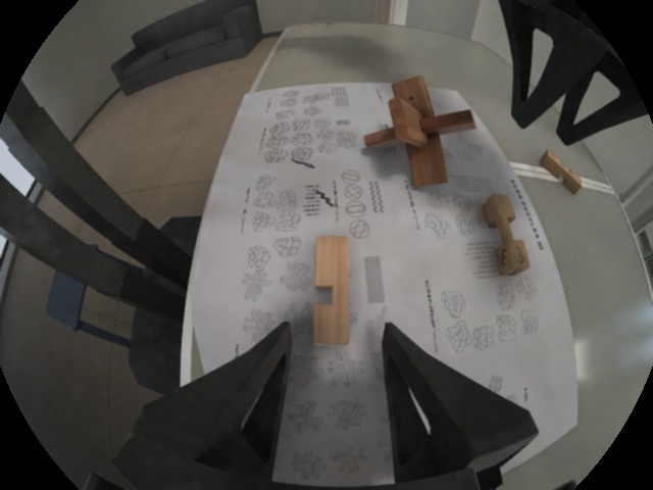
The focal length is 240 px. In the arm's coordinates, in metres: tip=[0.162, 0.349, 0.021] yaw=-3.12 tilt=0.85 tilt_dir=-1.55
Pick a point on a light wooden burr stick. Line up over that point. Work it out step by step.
Light wooden burr stick: pixel (332, 332)
Spot straight below the gripper: (337, 335)
Gap right in the picture: about -0.002 m
Gap up in the picture: about 0.002 m
Picture right, in the arm's axes = (cos(yaw), sin(yaw)) = (cos(-3.12), sin(-3.12)) = (-1.000, -0.022)
Picture up, in the arm's axes = (-sin(yaw), cos(yaw)) = (0.022, -1.000)
Move = gap right * picture right + gap up * picture up = -0.002 * (-1.000, -0.022) + 0.002 * (0.022, -1.000) = (0.002, -0.002) m
New position = tip + move = (0.162, 0.349) + (0.002, -0.002) = (0.164, 0.347) m
Distance to move = sqrt(0.002^2 + (-0.002)^2) = 0.003 m
Lined up to begin with (within 0.02 m)? 0.003 < 0.02, so yes
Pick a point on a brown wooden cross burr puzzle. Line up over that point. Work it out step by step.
Brown wooden cross burr puzzle: pixel (466, 121)
Spot straight below the gripper: (337, 335)
Gap right in the picture: about 0.088 m
Gap up in the picture: about 0.123 m
Picture right, in the arm's axes = (cos(yaw), sin(yaw)) = (cos(-3.12), sin(-3.12)) = (-1.000, -0.022)
Picture up, in the arm's axes = (-sin(yaw), cos(yaw)) = (0.022, -1.000)
Move = gap right * picture right + gap up * picture up = 0.088 * (-1.000, -0.022) + 0.123 * (0.022, -1.000) = (-0.085, -0.125) m
New position = tip + move = (0.162, 0.349) + (-0.085, -0.125) = (0.077, 0.224) m
Distance to move = sqrt((-0.085)^2 + (-0.125)^2) = 0.151 m
Lined up to begin with (within 0.02 m)? 0.151 >= 0.02, so no
